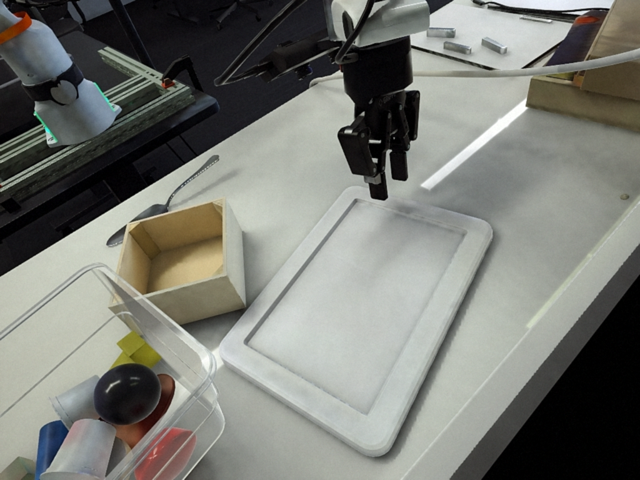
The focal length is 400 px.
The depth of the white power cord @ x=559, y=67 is 43.7 cm.
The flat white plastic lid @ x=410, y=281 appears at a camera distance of 43.4 cm.
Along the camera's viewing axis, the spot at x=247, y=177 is 63.3 cm out.
